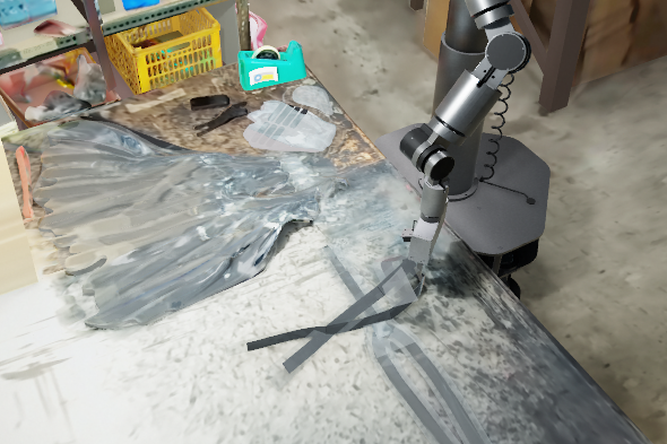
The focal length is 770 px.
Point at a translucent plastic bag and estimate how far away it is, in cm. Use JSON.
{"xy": [270, 127], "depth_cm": 215.7}
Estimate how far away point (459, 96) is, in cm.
150.3
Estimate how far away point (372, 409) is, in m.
1.547
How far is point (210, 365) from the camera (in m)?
1.645
